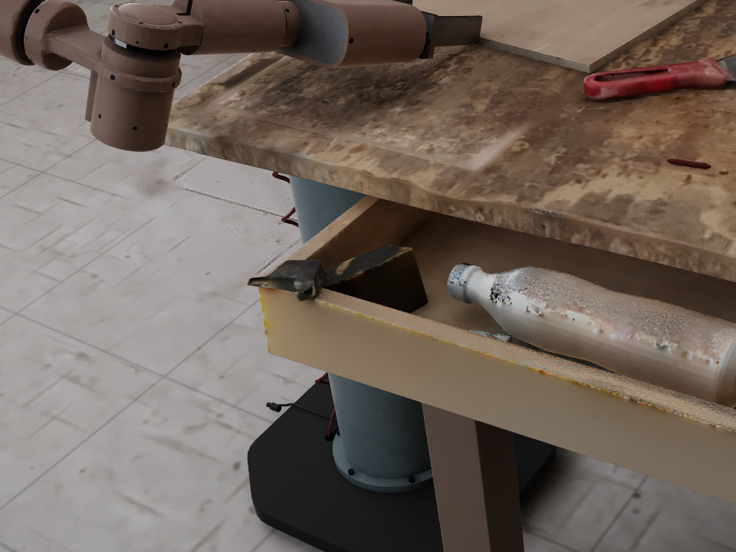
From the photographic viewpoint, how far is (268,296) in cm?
92.7

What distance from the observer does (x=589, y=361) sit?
882 millimetres

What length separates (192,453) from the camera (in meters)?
2.091

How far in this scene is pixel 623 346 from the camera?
2.706 ft

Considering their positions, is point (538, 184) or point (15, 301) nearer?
point (538, 184)

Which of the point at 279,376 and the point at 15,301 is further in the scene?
the point at 15,301

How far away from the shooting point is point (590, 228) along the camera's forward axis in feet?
2.843

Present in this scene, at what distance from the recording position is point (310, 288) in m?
0.891

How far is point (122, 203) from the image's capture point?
9.406ft

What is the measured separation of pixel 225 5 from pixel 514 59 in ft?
0.926

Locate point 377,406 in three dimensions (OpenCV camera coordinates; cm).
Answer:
(1.4, 19.3, 181.0)

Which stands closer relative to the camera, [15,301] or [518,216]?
[518,216]

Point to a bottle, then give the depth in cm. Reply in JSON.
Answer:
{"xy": [675, 335], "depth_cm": 80.6}

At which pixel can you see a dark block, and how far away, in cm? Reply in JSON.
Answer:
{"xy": [383, 278], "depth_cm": 93.5}

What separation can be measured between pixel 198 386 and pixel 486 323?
1377 millimetres

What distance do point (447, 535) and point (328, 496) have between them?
18.24 inches

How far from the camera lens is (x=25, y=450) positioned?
216.0 cm

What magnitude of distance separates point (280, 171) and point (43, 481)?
1.236 m

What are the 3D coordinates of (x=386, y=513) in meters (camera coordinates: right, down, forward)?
(0.028, 0.357, 1.846)
